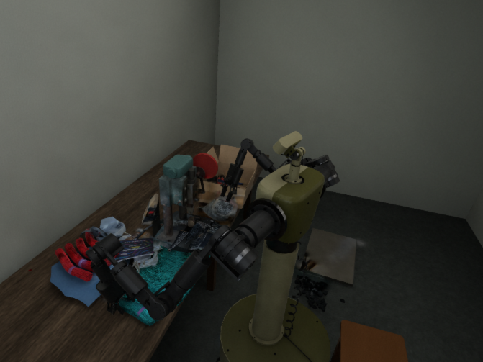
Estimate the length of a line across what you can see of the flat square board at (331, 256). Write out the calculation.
Physical size ~ 42.3 cm
Endpoints: (305, 249), (354, 263)
Size in pixels = sqrt((354 - 305)**2 + (263 - 249)**2) = 51 px
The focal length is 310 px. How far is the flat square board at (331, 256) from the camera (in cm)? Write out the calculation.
Depth = focal length * physical size / size in pixels = 310 * 42.3 / 51 = 257.1 cm
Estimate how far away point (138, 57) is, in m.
2.080
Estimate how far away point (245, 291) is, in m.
2.364
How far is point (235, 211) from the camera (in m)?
1.906
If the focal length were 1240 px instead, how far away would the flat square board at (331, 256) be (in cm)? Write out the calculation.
Depth = focal length * physical size / size in pixels = 1240 * 42.3 / 51 = 1028.5 cm
